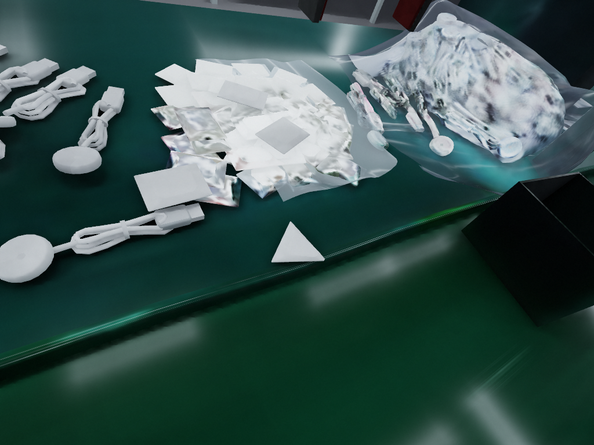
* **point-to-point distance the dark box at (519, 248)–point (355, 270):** 6 inches
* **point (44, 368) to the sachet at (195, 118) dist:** 8 inches
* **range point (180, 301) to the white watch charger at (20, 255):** 3 inches
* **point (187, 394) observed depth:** 7 inches
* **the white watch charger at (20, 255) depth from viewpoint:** 7 inches
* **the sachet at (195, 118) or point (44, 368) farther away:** the sachet at (195, 118)
